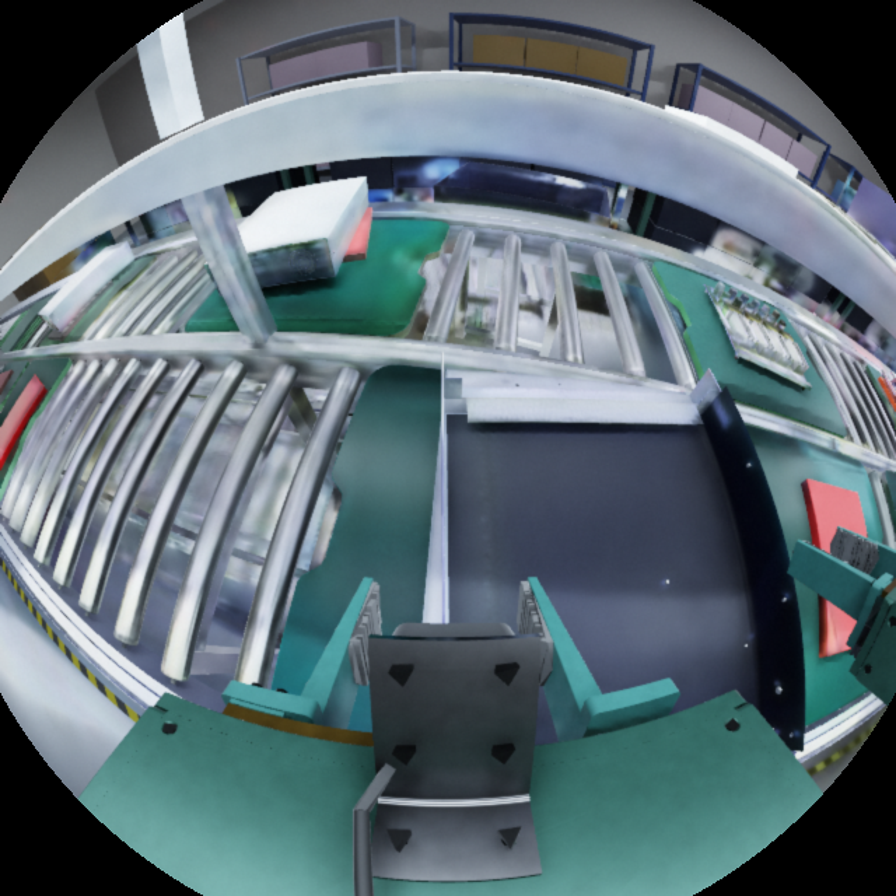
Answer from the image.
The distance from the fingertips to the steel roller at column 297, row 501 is 30.2 cm.
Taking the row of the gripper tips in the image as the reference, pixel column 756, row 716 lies below it.
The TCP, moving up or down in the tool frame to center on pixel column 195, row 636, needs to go 18.9 cm down.
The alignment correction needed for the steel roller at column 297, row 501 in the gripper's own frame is 17.9 cm left and 3.7 cm down.
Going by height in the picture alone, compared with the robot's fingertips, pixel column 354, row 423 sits higher.
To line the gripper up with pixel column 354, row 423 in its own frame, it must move 5.0 cm up.
